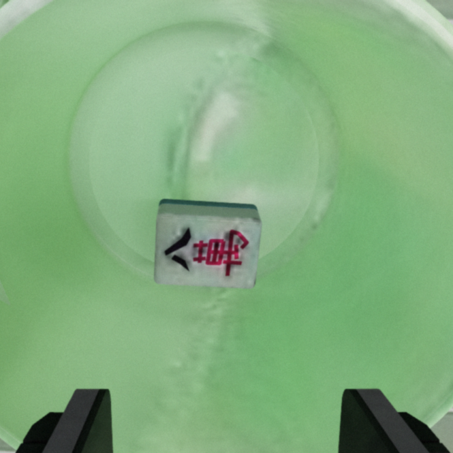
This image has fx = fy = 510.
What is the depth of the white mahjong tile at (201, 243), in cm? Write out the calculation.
Real size ≈ 4.4 cm
Edges: (155, 241), (259, 246)
Apparent size = √((259 - 155)² + (246 - 241)²) = 104 px
Distance from the camera = focal length · real size / apparent size = 510 · 4.4 / 104 = 21.6 cm
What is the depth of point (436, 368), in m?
0.142
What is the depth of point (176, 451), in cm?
16.5
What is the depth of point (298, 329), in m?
0.202
